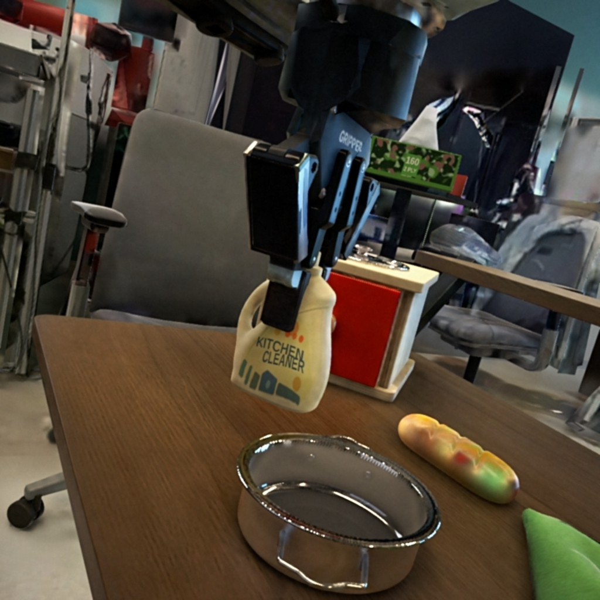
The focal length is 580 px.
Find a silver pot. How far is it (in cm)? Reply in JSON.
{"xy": [364, 537], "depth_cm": 29.6}
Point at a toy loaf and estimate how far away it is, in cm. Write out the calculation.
Location: (501, 488)
Endpoints: (402, 419), (516, 495)
Size in the image = sqrt((516 - 402)**2 + (495 - 419)**2) = 137 px
True size ~ 9.5 cm
Depth = focal length * true size / size in the image = 580 * 9.5 / 137 = 40.2 cm
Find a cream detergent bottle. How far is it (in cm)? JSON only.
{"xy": [260, 355], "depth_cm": 35.0}
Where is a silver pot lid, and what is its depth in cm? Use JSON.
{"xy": [357, 256], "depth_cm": 56.3}
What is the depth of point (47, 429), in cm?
176.5
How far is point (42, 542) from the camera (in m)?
1.282
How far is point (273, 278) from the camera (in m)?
0.326
